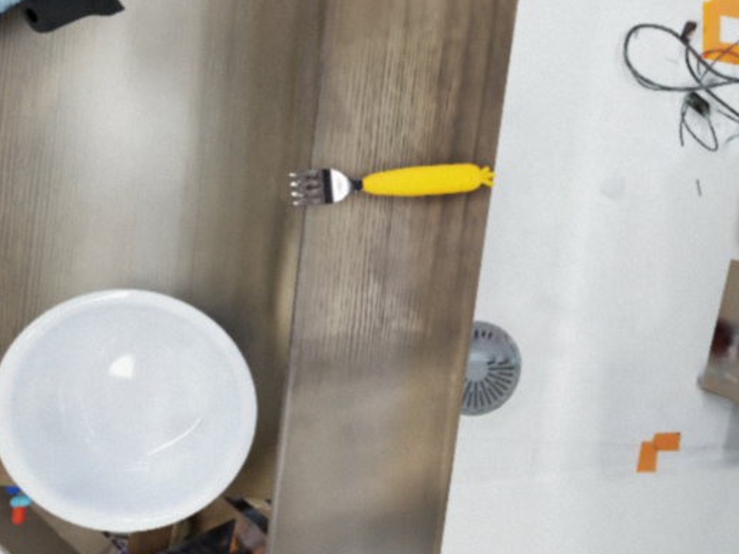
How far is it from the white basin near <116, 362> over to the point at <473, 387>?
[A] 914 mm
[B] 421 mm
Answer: A
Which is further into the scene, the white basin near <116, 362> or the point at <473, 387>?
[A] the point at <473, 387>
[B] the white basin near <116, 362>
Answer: A
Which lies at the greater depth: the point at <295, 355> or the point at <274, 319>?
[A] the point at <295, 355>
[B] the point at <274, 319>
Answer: B
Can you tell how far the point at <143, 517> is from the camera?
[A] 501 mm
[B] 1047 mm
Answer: A
